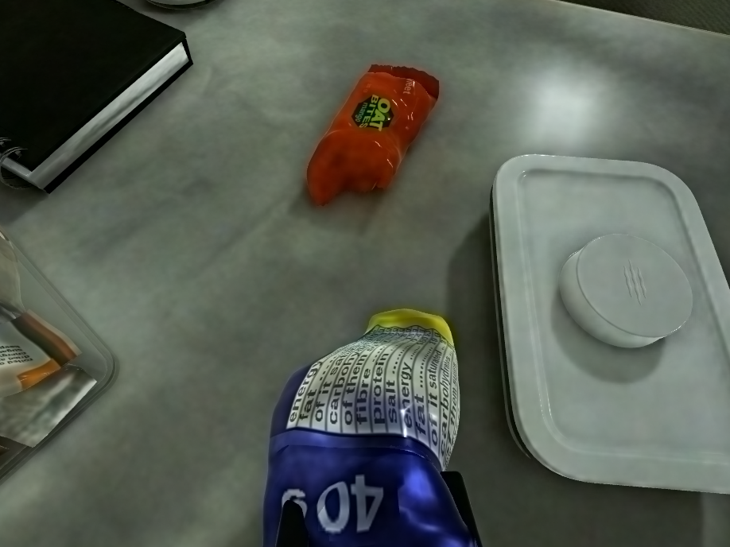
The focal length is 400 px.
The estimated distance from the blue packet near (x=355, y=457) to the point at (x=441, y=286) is 13.3 cm.
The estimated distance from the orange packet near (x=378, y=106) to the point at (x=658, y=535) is 25.4 cm.
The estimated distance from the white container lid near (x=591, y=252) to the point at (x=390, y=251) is 9.8 cm.
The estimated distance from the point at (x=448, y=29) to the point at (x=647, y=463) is 30.9 cm.
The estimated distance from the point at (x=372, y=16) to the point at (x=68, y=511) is 36.4 cm.
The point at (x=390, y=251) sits 22.8 cm from the camera.
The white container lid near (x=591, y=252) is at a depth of 18.4 cm.
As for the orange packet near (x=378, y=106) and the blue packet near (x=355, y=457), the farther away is the orange packet.
